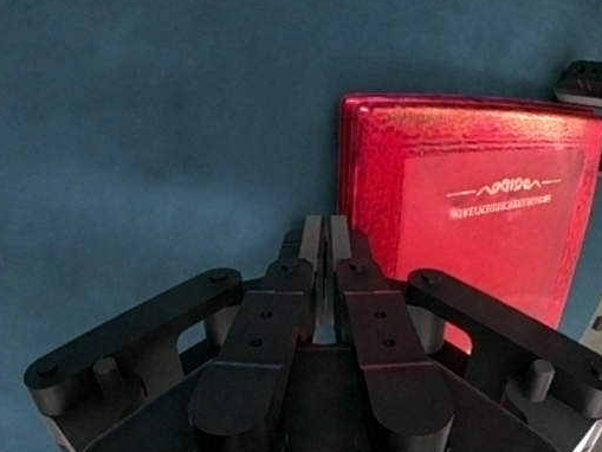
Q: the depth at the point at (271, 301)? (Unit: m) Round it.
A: 0.09 meters, roughly.
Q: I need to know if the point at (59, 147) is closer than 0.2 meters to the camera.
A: Yes
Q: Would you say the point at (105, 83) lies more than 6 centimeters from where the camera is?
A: Yes
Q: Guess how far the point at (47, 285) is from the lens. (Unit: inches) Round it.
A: Approximately 5 inches.
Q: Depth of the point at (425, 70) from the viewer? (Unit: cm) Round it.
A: Its depth is about 16 centimeters.
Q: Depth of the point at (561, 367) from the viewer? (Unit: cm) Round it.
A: Somewhere near 7 centimeters.
